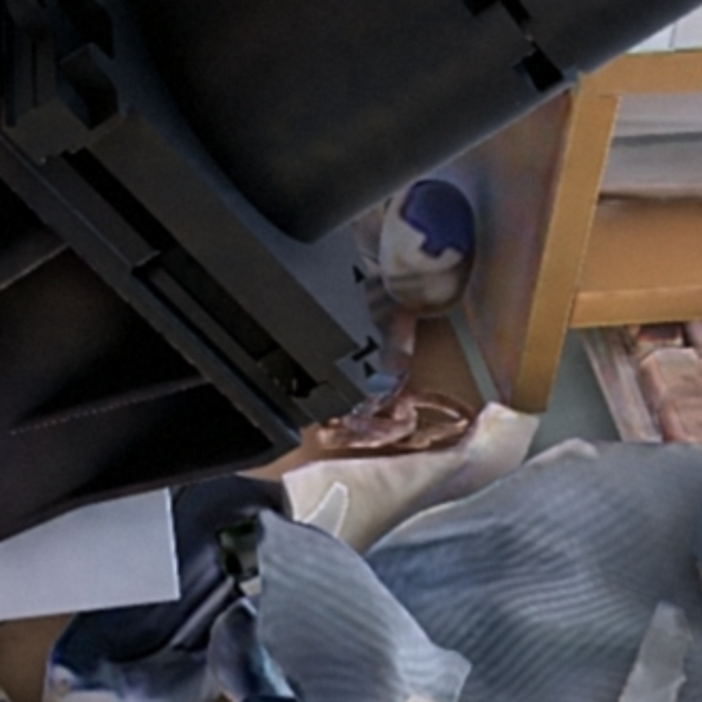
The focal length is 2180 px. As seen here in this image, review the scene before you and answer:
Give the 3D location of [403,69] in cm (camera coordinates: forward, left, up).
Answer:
(34.8, -0.8, 4.5)

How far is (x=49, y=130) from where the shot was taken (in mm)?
330

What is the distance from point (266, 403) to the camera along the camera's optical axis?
0.39m

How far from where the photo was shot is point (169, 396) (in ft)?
1.34

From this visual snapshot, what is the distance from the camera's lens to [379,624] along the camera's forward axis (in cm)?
48.7

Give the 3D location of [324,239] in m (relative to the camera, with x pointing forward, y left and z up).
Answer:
(0.388, 0.005, 0.020)

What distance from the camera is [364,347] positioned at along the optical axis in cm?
38.3

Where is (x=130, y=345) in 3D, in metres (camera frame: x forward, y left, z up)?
(0.398, 0.040, 0.001)

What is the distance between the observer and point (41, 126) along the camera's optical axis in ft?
1.08

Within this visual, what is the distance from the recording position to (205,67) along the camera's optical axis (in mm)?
353

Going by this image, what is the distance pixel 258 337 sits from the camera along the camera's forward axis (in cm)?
38.1

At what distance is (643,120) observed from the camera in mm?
634

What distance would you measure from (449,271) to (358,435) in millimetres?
62

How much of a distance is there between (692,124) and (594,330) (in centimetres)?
6.7
